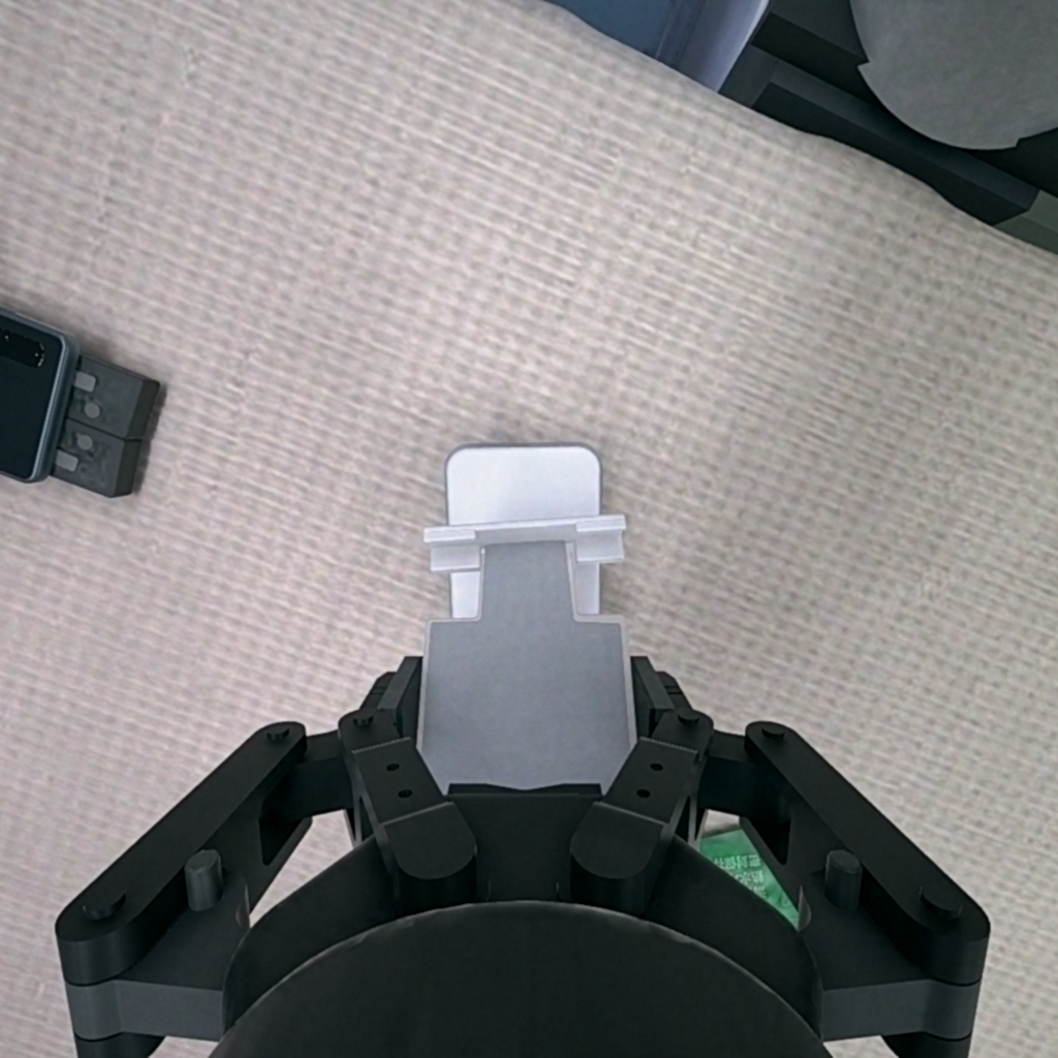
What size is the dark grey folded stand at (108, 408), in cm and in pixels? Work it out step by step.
Physical span ≈ 6.2 cm
Opposite edges: (87, 489), (120, 365)
Span in pixels = sqrt((120 - 87)^2 + (489 - 365)^2) = 128 px
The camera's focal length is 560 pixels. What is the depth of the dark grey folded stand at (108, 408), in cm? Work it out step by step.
Distance = focal length * physical span / span in pixels = 560 * 6.2 / 128 = 27.1 cm
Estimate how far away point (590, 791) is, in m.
0.113
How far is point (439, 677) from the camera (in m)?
0.169
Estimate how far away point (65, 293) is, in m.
0.271
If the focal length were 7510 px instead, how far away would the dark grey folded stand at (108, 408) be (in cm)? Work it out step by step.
Distance = focal length * physical span / span in pixels = 7510 * 6.2 / 128 = 363.8 cm
